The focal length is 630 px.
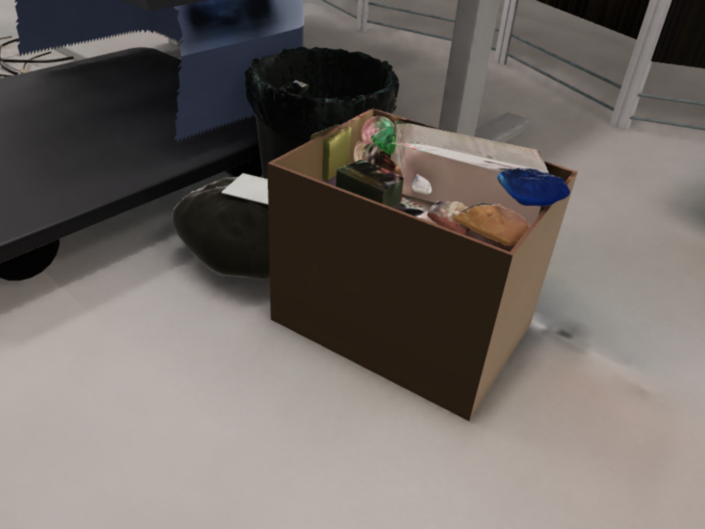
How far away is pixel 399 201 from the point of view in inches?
34.53

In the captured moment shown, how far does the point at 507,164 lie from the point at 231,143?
1.859 ft

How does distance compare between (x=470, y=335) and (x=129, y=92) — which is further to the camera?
(x=129, y=92)

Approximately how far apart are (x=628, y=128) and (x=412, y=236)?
1.155 m

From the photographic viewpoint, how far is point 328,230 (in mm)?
803

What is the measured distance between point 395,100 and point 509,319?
16.95 inches

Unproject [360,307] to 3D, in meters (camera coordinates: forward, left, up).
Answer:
(0.840, -0.011, -0.058)

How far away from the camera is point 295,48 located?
3.703 ft

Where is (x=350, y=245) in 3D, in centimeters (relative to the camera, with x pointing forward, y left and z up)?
(79.5, 0.2, 2.4)

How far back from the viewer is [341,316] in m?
0.869

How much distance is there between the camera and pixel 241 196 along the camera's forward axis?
0.959m

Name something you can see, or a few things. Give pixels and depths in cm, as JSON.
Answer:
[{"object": "olive block", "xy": [335, 147], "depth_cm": 89.9}, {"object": "blue bag", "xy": [541, 192], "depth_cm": 74.2}, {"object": "white card", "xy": [246, 184], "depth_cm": 98.9}, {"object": "orange-tan packet", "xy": [484, 213], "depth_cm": 75.2}]

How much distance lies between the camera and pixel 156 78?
141.3 cm

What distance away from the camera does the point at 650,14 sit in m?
1.491

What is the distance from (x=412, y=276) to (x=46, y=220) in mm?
563

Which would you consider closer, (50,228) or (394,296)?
(394,296)

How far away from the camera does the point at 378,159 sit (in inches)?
34.97
